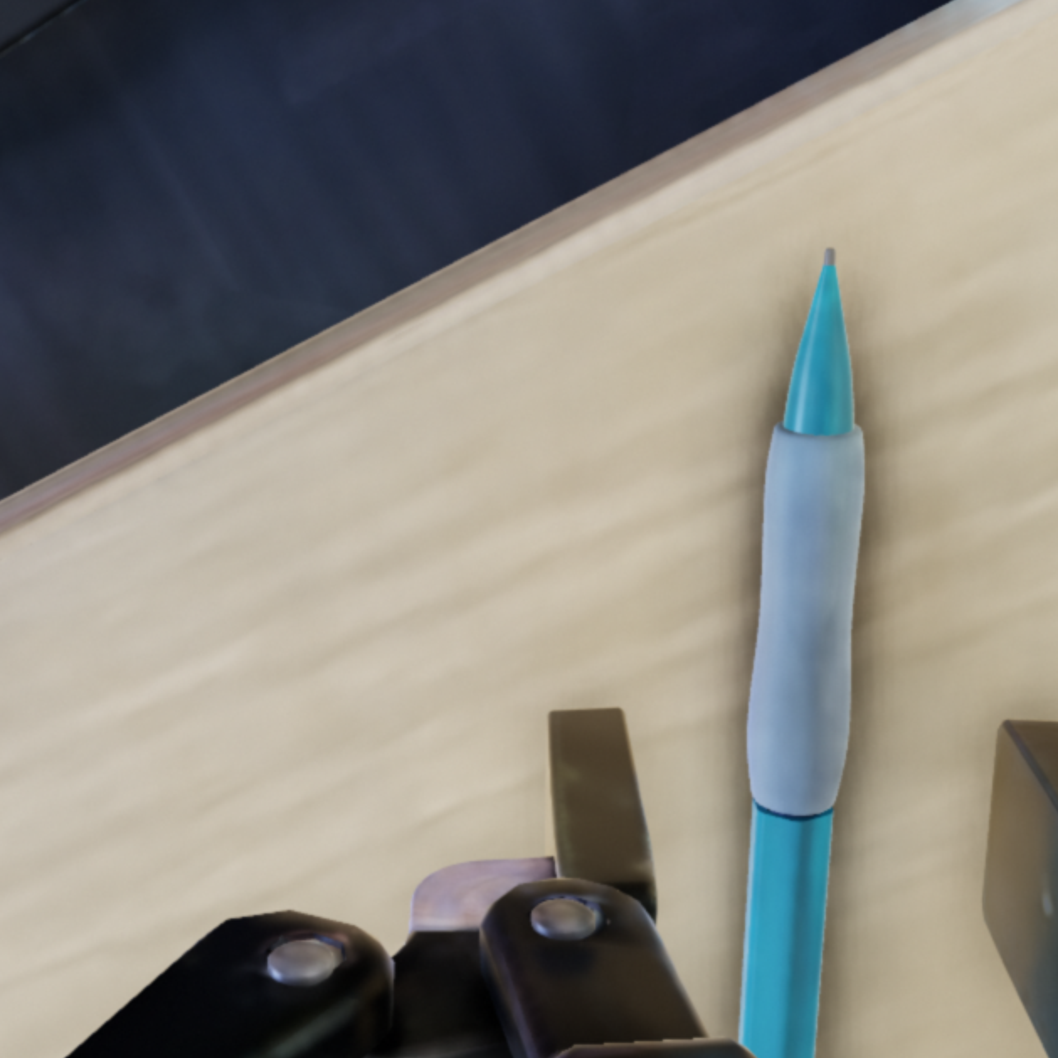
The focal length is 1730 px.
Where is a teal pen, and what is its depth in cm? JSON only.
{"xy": [808, 702], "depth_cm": 17.5}
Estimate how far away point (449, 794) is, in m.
0.192
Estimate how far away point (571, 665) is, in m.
0.187
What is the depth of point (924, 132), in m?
0.167
